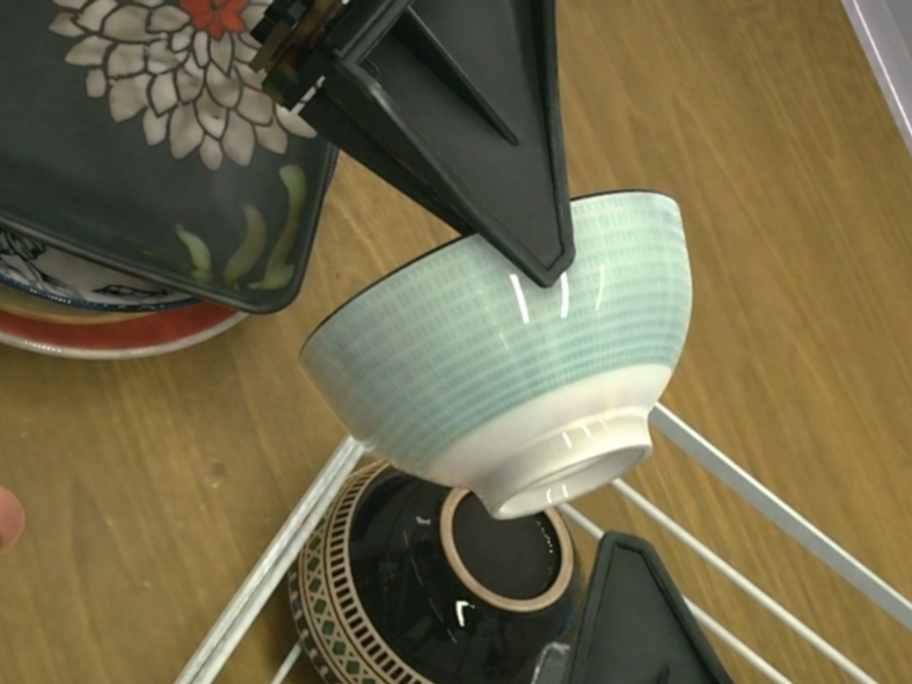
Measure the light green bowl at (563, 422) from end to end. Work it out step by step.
True size ≈ 9.9 cm
Opposite edges: (354, 439), (691, 290)
Size in the image = sqrt((691 - 354)^2 + (439 - 290)^2) = 368 px
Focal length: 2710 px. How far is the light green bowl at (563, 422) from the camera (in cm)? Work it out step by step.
Distance from the camera = focal length * true size / size in the image = 2710 * 9.9 / 368 = 72.9 cm
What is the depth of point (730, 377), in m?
1.141
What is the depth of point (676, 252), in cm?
72.7
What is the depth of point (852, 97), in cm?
124.5
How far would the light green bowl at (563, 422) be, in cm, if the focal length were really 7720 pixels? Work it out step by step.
Distance from the camera = focal length * true size / size in the image = 7720 * 9.9 / 368 = 207.7 cm
